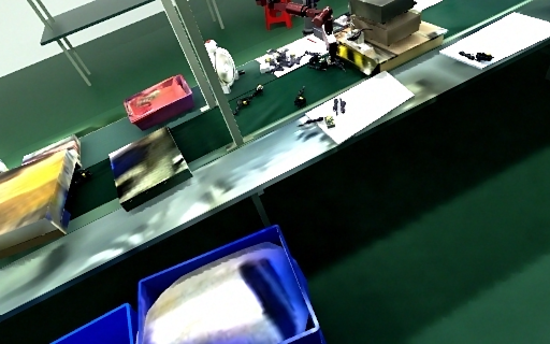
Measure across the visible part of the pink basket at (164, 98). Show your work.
True size: about 35.0 cm
Edge pixels: (131, 112), (181, 87)
Size in the image = sqrt((181 - 131)^2 + (112 - 87)^2) = 56 px
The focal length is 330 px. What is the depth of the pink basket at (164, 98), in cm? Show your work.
Distance = focal length * true size / size in the image = 330 * 35.0 / 56 = 206.2 cm
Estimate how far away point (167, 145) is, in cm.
172.4
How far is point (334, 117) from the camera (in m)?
1.643
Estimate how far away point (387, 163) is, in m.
2.414
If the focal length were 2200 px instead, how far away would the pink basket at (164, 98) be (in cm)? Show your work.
Distance = focal length * true size / size in the image = 2200 * 35.0 / 56 = 1375.0 cm
